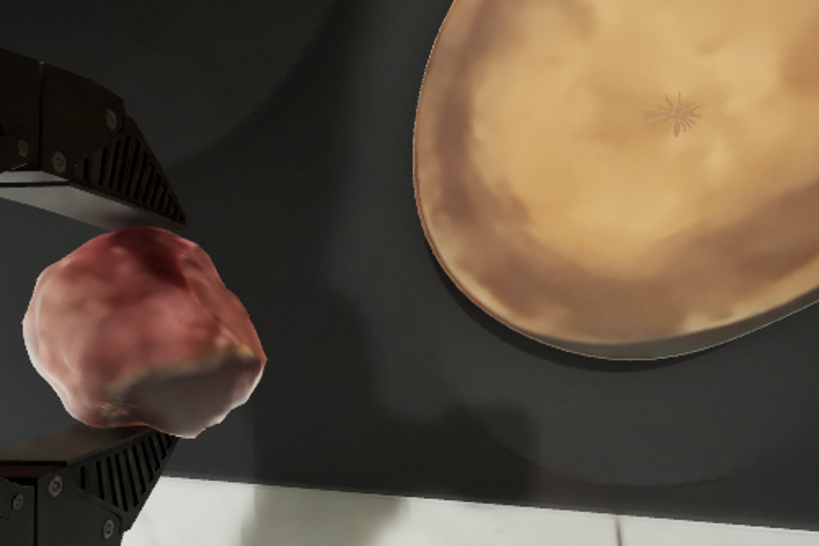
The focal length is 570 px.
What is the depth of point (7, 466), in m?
0.129
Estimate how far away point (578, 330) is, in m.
0.303
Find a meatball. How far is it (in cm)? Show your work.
Pixel: (155, 299)
Opposite edges: (77, 248), (203, 429)
Size in pixels = √((203 - 77)² + (429 - 248)²) = 221 px
Physical size ≈ 6.5 cm
Distance from the camera = focal length × physical size / size in pixels = 570 × 6.5 / 221 = 16.8 cm
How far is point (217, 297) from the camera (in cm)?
17.8
